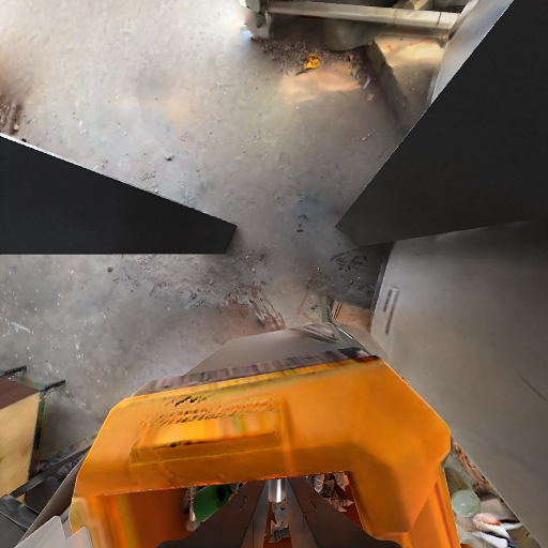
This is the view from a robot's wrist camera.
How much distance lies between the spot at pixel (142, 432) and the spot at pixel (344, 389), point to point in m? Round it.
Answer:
It comes to 0.11 m.
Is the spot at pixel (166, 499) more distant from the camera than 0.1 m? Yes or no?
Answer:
yes
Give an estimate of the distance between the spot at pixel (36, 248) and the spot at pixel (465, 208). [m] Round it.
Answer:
The distance is about 0.57 m.
